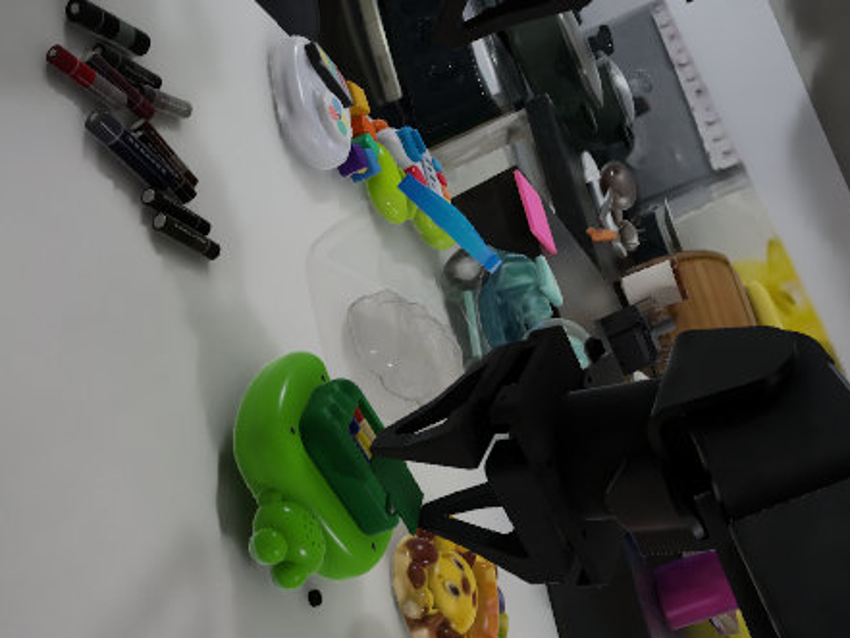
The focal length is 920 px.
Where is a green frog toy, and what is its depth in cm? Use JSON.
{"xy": [326, 473], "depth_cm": 47.0}
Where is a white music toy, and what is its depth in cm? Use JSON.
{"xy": [334, 110], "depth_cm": 68.4}
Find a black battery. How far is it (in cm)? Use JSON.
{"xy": [124, 64], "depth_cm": 48.9}
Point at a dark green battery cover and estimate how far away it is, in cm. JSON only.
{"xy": [409, 504], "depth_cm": 45.5}
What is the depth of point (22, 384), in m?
0.361
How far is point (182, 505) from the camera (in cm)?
42.5
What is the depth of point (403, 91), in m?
1.504
